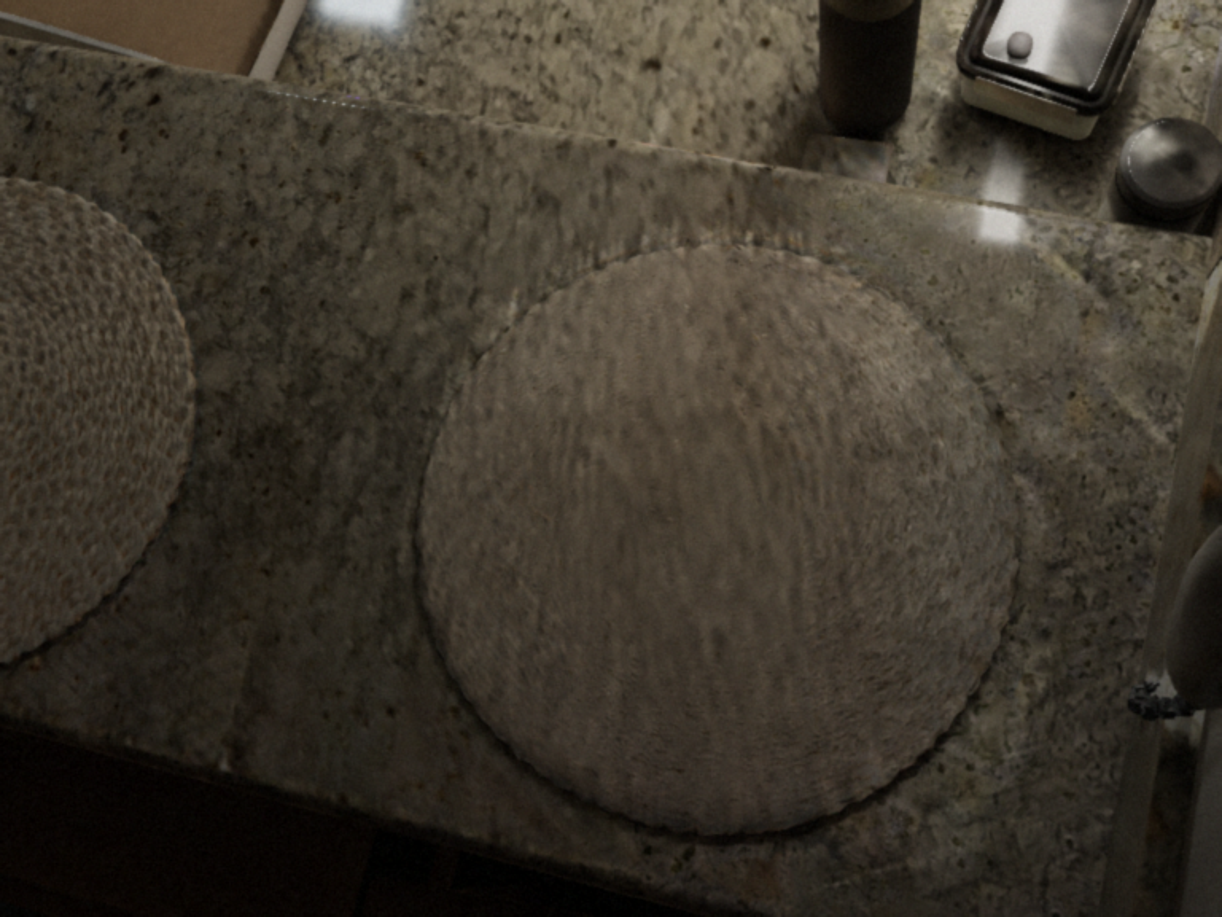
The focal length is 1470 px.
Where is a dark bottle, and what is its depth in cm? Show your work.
Location: (883, 34)
Edge pixels: (819, 66), (914, 66)
Apparent size = 914 - 819 = 95 px
True size: about 6.9 cm
Depth = focal length * true size / apparent size = 1470 * 6.9 / 95 = 106.8 cm
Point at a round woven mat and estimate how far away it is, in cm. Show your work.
Location: (737, 433)
Edge pixels: (450, 404), (986, 672)
Apparent size = sqrt((986 - 450)^2 + (672 - 404)^2) = 599 px
True size: about 39.3 cm
Depth = focal length * true size / apparent size = 1470 * 39.3 / 599 = 96.4 cm
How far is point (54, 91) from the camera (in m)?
1.121
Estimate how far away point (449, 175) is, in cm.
105.3
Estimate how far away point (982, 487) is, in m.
0.936
